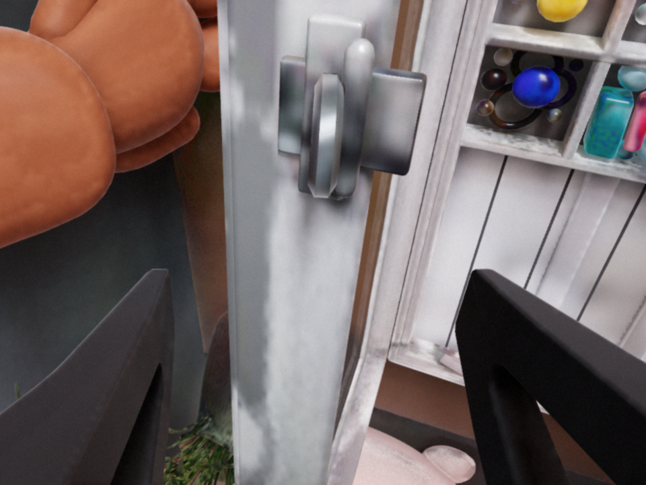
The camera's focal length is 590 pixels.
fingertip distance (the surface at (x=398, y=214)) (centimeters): 22.1
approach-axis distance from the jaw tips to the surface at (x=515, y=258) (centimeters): 17.4
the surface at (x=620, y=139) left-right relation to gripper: right
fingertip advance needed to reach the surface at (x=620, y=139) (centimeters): 15.2
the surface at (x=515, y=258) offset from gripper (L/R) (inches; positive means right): +5.3
